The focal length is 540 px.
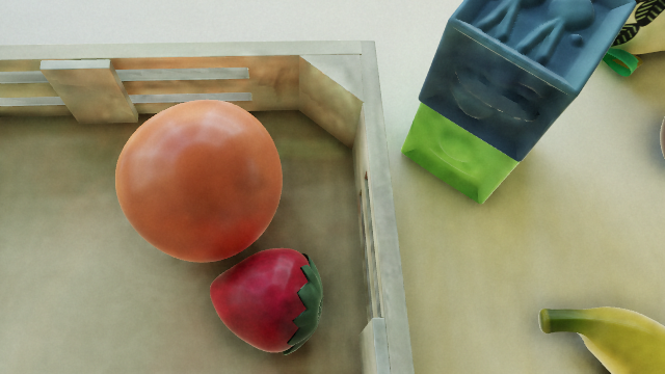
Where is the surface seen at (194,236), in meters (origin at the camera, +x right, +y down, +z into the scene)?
(-0.055, 0.020, 0.216)

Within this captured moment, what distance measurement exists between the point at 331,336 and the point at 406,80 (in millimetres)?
155

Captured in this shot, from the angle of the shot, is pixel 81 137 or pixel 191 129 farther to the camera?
pixel 81 137

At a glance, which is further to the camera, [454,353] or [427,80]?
[454,353]

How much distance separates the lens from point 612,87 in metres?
0.33

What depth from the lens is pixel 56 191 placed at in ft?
0.91

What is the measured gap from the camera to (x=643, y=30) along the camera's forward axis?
317 mm

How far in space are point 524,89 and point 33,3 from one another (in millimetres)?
289

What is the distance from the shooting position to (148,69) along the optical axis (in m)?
0.26

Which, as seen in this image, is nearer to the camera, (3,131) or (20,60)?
(20,60)

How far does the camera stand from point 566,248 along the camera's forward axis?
288 millimetres

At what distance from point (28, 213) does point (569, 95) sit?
0.828 feet

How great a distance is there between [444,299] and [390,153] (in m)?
0.09

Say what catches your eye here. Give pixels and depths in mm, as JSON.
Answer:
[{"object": "orange", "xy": [171, 174], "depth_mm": 208}, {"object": "small red fruit", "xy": [291, 308], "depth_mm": 222}]

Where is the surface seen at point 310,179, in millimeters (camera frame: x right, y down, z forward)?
(-12, -4, 288)

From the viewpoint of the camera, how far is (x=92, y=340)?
0.25 metres

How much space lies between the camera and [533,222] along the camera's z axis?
29.2 cm

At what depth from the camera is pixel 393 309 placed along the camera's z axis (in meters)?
0.21
